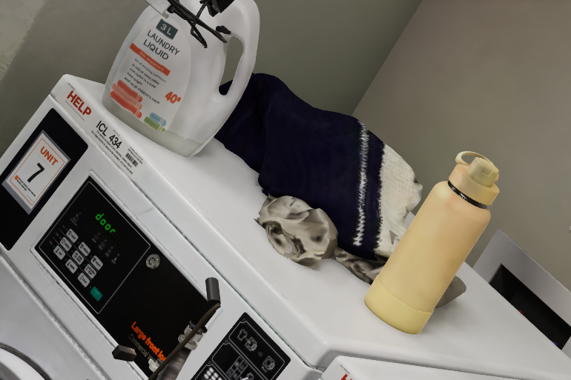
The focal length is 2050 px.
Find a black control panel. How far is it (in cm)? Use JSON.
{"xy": [135, 287], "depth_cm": 281.8}
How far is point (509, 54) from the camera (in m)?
3.488
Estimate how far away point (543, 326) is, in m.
3.467
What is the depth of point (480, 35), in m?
3.533
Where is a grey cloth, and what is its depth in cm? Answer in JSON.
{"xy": [312, 229], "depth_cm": 287.8}
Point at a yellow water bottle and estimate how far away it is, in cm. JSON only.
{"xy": [422, 284], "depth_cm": 281.2}
